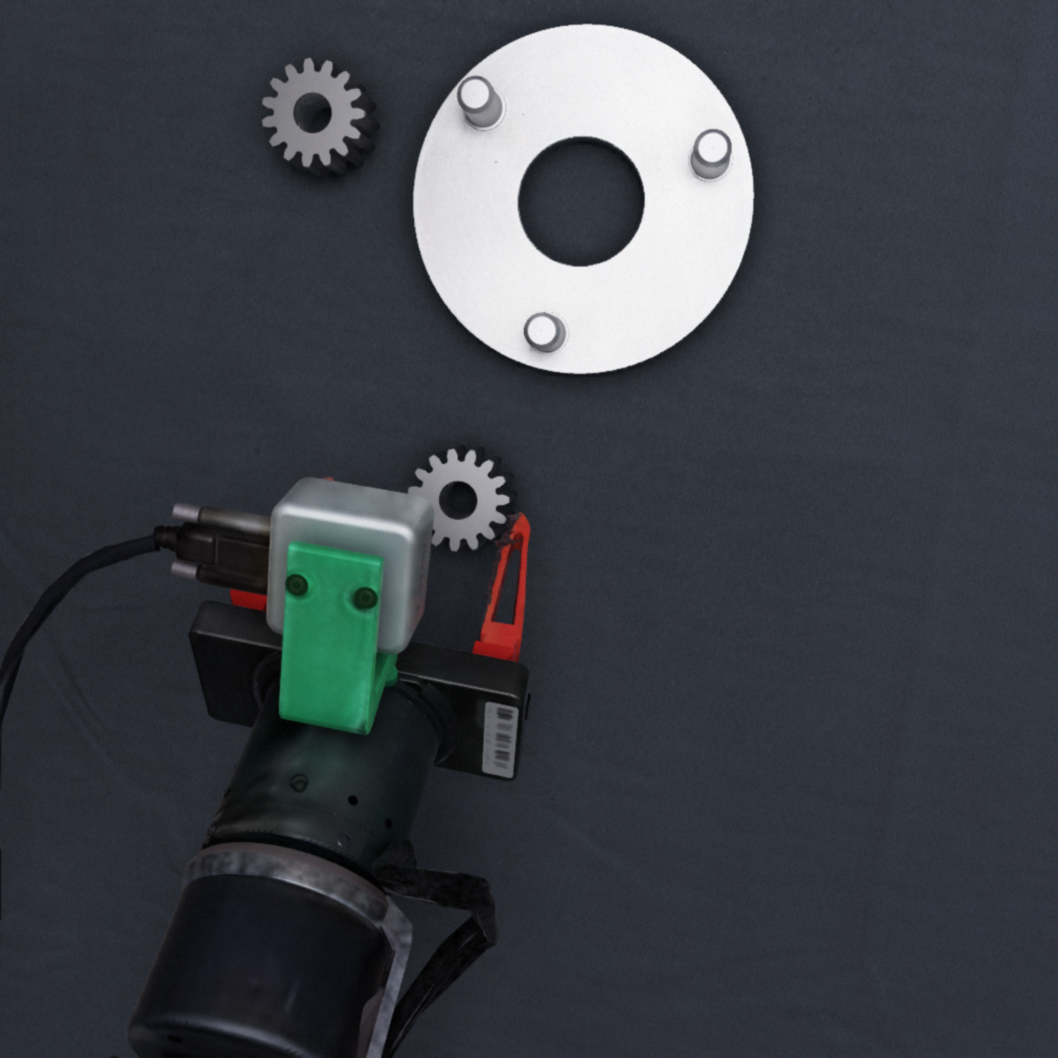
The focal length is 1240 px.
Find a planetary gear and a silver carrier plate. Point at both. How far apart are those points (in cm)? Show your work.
Planetary gear: at (481, 476), depth ≈ 49.9 cm
Silver carrier plate: at (530, 117), depth ≈ 49.8 cm
Gap across the image ≈ 14.5 cm
Depth gap = 49.9 - 49.8 = 0.1 cm
Total distance = √(gap across the image² + depth gap²) = √(14.5² + 0.1²) = 14.5 cm
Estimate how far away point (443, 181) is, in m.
0.504
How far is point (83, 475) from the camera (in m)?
0.545
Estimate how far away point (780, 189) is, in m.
0.498
